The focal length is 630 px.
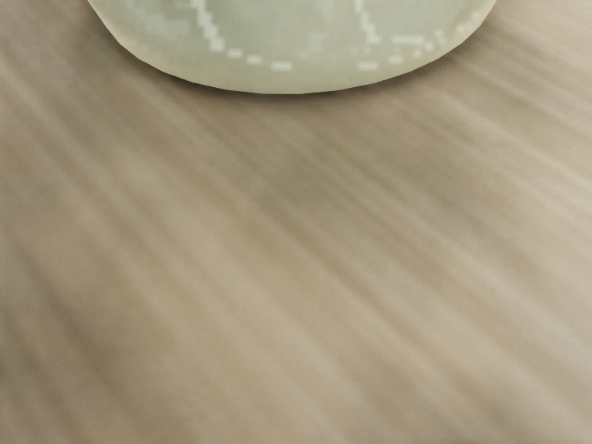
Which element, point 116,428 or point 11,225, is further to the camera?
point 11,225

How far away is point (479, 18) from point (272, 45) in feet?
0.168

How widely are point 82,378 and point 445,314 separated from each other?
0.196 feet

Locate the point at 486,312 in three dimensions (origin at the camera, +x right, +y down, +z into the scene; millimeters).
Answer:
(32, 15, 105)

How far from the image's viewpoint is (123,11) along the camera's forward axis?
0.429 feet

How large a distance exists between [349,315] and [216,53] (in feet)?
0.195

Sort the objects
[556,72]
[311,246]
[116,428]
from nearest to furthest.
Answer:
[116,428] → [311,246] → [556,72]

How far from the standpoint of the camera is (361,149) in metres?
0.131

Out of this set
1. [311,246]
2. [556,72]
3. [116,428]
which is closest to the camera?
[116,428]

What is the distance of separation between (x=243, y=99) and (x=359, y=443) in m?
0.081

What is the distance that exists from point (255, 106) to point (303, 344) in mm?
60

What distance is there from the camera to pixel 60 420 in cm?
9.6

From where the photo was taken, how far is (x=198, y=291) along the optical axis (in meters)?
0.110

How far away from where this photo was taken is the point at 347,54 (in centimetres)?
12.7

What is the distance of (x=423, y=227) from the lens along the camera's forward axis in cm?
11.7

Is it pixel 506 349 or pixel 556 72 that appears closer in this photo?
pixel 506 349

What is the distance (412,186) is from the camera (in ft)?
0.407

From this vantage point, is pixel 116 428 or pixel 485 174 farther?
pixel 485 174

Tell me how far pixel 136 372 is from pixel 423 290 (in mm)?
49

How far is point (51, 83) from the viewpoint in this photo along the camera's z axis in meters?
0.150

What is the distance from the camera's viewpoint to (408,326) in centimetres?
10.4

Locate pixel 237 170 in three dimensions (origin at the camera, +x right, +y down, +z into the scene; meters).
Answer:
(-0.012, -0.010, 0.129)

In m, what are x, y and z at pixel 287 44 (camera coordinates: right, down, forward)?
(-0.002, -0.034, 0.123)
